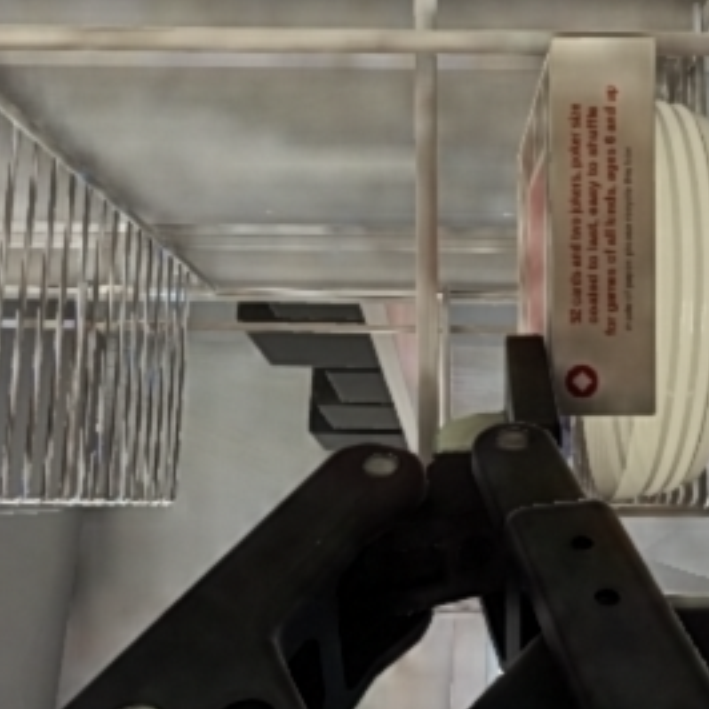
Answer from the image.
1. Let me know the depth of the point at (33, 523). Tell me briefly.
The camera is separated from the point at (33, 523) by 1.589 m.
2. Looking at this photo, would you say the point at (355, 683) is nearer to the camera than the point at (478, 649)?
yes
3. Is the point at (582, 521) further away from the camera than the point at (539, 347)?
no
